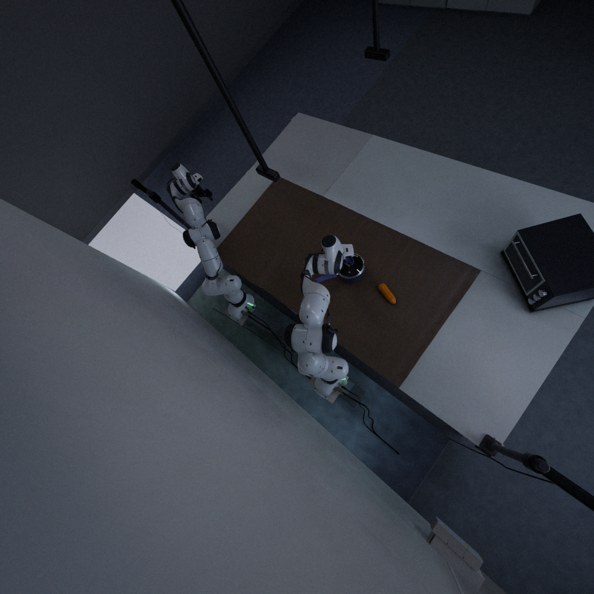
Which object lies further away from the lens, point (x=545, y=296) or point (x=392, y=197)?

point (x=392, y=197)

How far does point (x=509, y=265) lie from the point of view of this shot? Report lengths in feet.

approx. 5.0 feet

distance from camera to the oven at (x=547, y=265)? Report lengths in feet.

approx. 4.2 feet

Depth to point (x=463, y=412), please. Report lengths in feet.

approx. 4.5 feet

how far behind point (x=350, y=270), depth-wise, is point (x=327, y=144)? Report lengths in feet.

approx. 2.3 feet

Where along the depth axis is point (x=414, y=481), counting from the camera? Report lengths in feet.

approx. 6.4 feet

